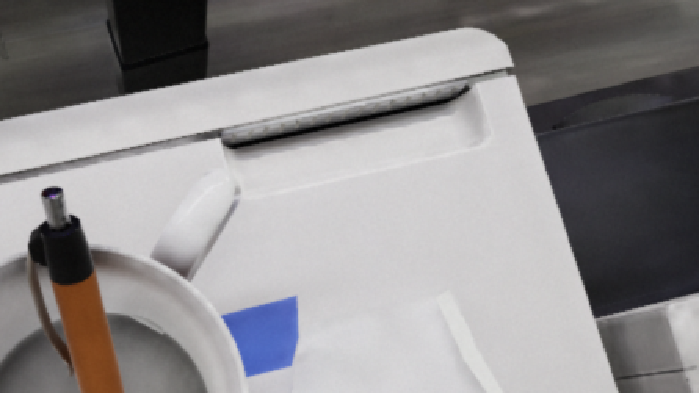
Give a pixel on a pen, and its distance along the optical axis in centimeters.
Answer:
(93, 348), 24.6 centimeters

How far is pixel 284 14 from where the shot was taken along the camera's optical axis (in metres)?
1.455

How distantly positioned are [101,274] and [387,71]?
0.162m

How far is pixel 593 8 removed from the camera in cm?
155.9

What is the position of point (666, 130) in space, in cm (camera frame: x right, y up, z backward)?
(18.8, 3.9, -58.0)

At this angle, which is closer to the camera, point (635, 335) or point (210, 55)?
point (635, 335)

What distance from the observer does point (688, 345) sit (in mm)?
350

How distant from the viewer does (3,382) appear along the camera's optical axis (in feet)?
1.016

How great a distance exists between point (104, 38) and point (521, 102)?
3.668 ft

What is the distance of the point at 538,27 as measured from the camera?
5.027 feet

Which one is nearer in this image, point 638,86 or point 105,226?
point 105,226

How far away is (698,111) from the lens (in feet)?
1.935

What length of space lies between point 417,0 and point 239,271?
121.8 cm

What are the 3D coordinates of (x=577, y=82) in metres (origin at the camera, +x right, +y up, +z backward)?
(0.357, 0.179, -1.522)

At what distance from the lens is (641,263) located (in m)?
0.524

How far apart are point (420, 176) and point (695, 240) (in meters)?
0.238

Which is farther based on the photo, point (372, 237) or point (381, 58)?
point (381, 58)

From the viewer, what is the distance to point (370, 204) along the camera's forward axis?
0.358 metres
